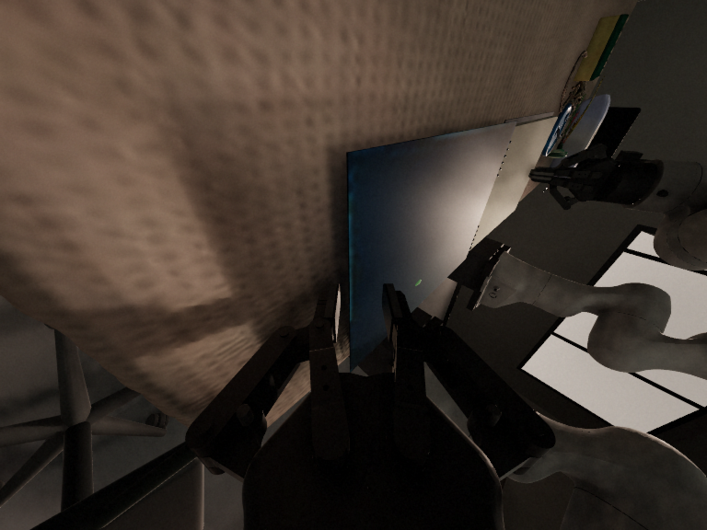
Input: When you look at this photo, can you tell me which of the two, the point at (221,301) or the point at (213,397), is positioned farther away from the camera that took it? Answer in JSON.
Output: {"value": "point at (213,397)"}
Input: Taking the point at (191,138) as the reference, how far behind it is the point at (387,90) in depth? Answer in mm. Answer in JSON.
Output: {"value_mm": 54}
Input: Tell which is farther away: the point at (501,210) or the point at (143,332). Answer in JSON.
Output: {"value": "point at (501,210)"}
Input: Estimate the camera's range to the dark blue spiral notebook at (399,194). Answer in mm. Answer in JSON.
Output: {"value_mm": 157}
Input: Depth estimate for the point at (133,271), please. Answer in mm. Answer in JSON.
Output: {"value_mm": 89}
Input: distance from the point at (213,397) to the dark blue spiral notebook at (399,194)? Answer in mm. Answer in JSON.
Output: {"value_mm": 184}
